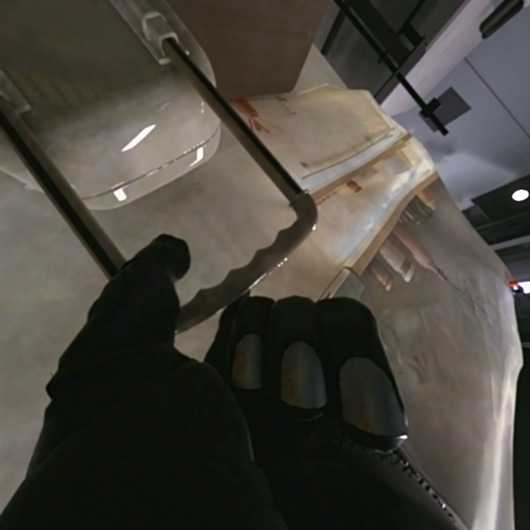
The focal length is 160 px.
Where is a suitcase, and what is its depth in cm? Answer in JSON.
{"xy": [98, 94], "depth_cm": 11.4}
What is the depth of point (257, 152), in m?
0.112
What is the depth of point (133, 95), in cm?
11.9
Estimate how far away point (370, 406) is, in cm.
3.2
